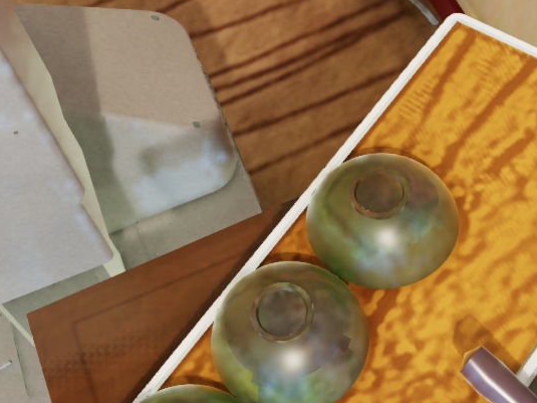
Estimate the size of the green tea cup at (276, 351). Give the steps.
Real span ≈ 7.9 cm
Edges: (233, 395), (345, 283)
Span in the image = √((345 − 233)² + (395 − 283)²) = 158 px
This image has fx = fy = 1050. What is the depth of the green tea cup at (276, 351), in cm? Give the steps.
Distance from the camera = focal length × real span / span in the image = 1050 × 7.9 / 158 = 52.5 cm
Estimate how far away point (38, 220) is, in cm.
98.4
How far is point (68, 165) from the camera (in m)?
0.938
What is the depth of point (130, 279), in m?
0.603
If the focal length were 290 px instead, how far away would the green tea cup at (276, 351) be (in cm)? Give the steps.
Distance from the camera = focal length × real span / span in the image = 290 × 7.9 / 158 = 14.5 cm
